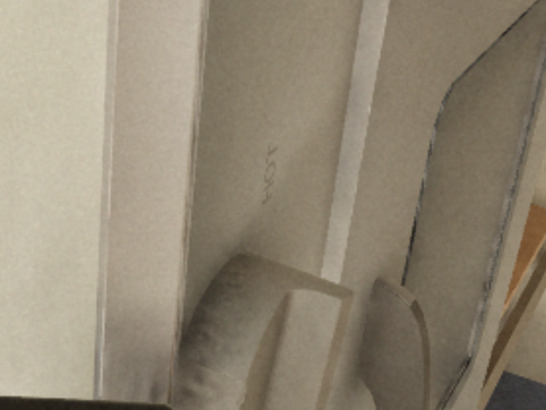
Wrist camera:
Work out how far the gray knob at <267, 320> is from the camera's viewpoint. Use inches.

About 7.7 in.

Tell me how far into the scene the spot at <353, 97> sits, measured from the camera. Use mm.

About 247 mm.

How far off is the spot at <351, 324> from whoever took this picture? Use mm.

About 292 mm.

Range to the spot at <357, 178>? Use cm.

About 25.4 cm.

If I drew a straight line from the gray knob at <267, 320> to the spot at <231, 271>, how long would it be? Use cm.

About 1.4 cm.

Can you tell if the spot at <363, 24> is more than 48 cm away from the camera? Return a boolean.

False

